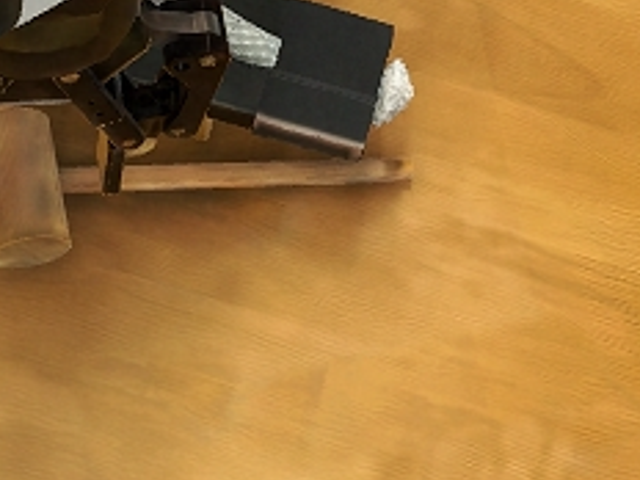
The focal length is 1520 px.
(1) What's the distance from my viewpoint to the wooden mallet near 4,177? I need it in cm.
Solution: about 65.1 cm
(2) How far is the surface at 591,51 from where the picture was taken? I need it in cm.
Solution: about 77.8 cm
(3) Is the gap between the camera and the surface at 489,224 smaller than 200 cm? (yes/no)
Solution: yes
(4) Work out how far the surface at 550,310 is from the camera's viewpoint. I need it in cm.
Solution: about 69.9 cm
